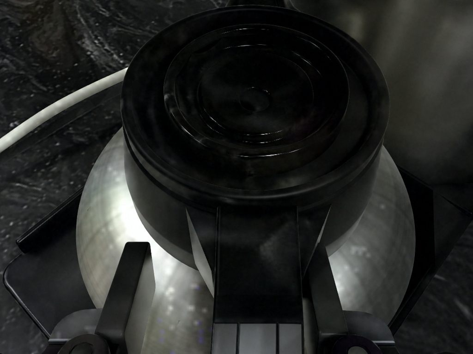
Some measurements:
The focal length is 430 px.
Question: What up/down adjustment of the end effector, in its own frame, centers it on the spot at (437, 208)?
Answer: 0.062 m down.

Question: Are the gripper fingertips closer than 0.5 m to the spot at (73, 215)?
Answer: Yes.

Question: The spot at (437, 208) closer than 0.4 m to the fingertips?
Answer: Yes.

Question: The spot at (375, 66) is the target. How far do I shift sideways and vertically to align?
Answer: 0.052 m to the right / 0.055 m up.

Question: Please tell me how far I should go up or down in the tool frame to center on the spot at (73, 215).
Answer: 0.081 m down.

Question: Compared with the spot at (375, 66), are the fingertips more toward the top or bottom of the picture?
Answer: Bottom.

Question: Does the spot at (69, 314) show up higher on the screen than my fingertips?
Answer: No.

